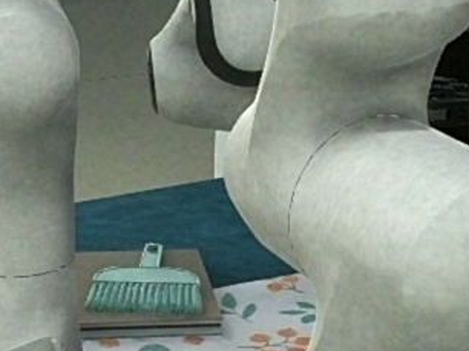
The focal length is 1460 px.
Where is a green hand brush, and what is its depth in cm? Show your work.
Pixel: (160, 295)
Endpoints: (93, 278), (198, 278)
Span in pixels = 198 - 93 = 105 px
Actual span ~ 11.4 cm
Depth = focal length * actual span / span in pixels = 1460 * 11.4 / 105 = 158.5 cm
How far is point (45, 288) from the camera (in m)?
1.267
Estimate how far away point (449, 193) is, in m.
0.724
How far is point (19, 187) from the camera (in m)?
1.222
